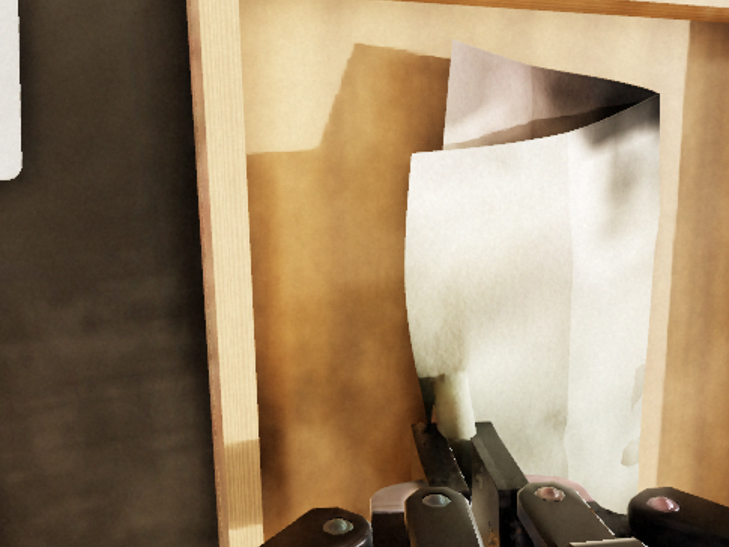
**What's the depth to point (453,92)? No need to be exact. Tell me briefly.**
17 centimeters, roughly.

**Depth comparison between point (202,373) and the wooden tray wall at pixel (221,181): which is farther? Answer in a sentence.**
That would be point (202,373).

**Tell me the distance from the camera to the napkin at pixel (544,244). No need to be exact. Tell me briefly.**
17 centimeters from the camera.

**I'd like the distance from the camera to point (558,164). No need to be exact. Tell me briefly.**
Around 17 centimeters.

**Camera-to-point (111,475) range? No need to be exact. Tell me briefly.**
Roughly 17 centimeters from the viewpoint.

